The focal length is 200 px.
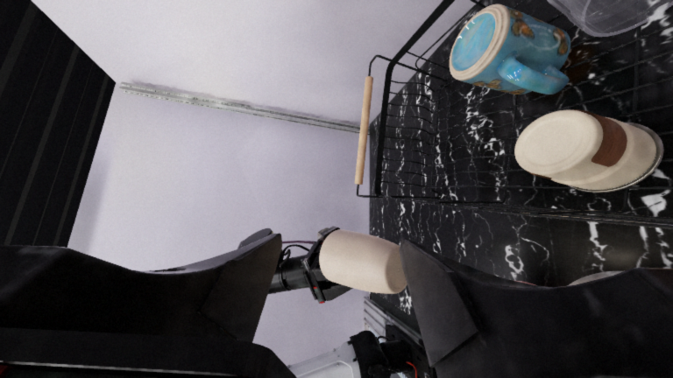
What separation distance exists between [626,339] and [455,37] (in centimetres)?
64.3

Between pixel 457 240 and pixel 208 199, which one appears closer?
pixel 457 240

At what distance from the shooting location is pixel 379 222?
2.529ft

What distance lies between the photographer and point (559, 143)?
20.0cm

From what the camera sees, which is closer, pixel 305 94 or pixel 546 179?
pixel 546 179

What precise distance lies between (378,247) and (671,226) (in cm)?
19.4

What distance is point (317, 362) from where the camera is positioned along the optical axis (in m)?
0.463

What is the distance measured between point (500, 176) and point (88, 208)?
1.112 meters

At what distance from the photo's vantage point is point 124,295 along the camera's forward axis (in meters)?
0.045

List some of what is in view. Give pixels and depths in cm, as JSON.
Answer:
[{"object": "blue cup", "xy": [497, 53], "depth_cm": 24.7}, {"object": "black wire dish rack", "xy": [365, 115], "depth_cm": 46.6}, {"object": "beige cup", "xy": [366, 267], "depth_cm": 23.5}]

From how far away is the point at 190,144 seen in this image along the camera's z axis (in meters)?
0.763

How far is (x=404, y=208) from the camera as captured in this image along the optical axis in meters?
0.624

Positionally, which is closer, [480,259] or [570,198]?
[570,198]

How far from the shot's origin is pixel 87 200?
650 millimetres

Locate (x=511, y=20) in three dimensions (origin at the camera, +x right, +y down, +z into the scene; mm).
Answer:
(201, -194, 235)

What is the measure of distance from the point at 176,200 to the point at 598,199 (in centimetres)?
99.5

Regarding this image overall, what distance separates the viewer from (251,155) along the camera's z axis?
0.818 metres

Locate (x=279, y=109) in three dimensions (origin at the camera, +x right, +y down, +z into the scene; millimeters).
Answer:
(-240, -336, 868)
